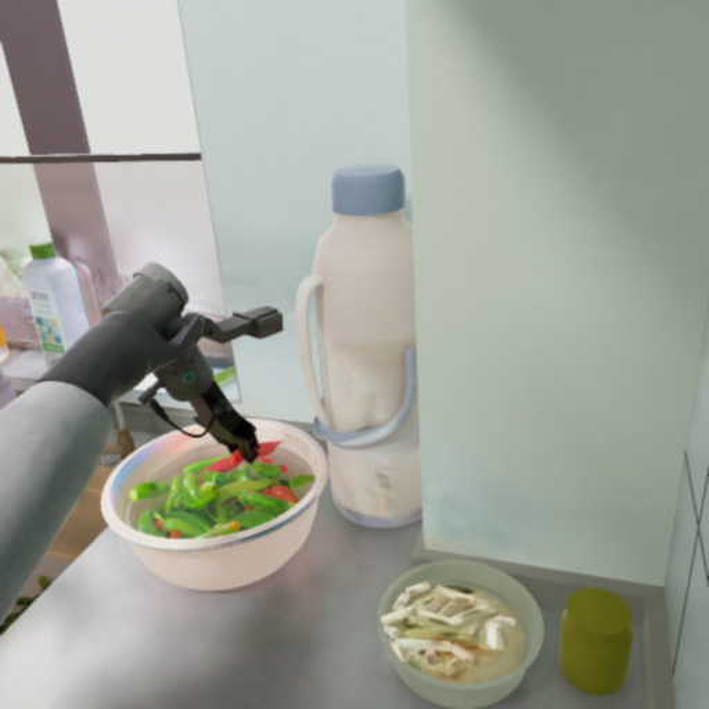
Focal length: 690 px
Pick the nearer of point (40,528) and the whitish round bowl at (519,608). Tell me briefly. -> Looks like point (40,528).
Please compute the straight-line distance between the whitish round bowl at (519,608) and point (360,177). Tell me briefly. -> Somewhere around 0.499 m.
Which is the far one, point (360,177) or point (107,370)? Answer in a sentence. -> It's point (360,177).
